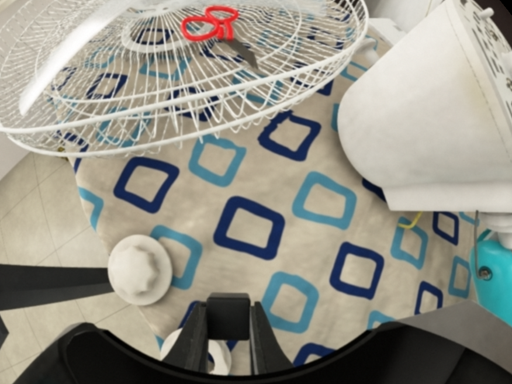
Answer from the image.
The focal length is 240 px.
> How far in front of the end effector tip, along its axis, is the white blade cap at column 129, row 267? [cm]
~4.5cm
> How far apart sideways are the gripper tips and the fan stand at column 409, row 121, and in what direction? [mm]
100mm right
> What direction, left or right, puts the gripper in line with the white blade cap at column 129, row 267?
left
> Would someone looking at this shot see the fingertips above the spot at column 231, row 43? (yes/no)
no
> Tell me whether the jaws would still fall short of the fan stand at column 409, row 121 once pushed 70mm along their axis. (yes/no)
no
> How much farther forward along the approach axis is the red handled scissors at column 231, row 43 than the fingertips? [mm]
~147mm
